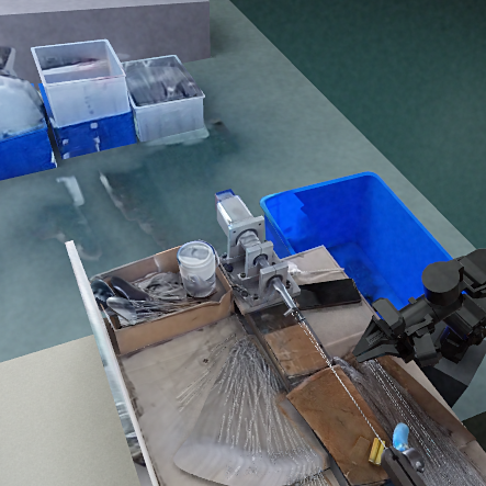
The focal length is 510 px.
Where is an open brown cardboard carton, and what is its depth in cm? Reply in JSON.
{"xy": [214, 313], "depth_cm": 114.9}
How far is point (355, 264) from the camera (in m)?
1.857
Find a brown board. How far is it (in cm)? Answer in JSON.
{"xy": [351, 443], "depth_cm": 94.8}
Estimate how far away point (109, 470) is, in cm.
97.4
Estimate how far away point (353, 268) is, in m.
1.847
